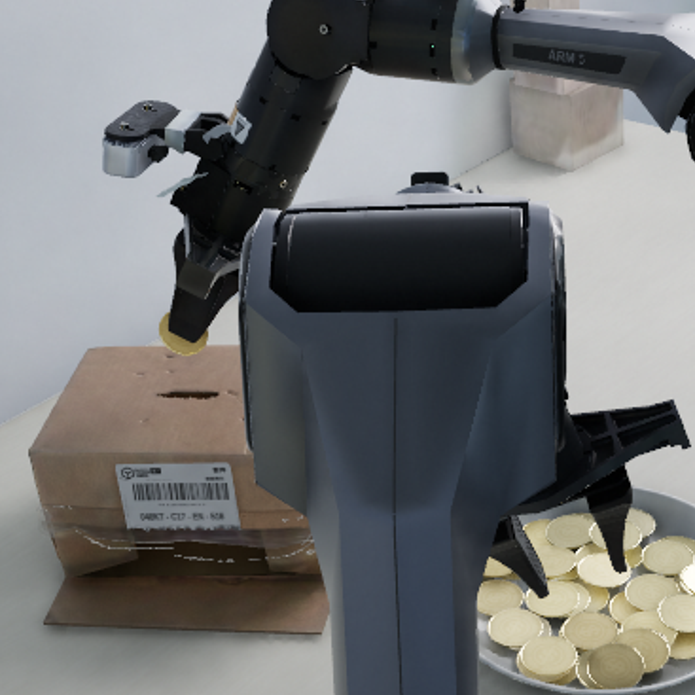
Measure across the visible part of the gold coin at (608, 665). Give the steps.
True span: about 3.4 cm
Edges: (585, 665), (643, 665)
Span in pixels = 643 - 585 = 58 px
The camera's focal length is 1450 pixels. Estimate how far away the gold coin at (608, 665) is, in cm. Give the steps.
Distance from the camera = focal length * true span / span in pixels = 1450 * 3.4 / 58 = 85.0 cm
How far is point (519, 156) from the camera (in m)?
1.523
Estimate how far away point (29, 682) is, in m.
0.912
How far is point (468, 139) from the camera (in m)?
1.490
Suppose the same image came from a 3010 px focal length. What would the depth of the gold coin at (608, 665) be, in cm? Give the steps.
Distance from the camera = focal length * true span / span in pixels = 3010 * 3.4 / 58 = 176.4 cm
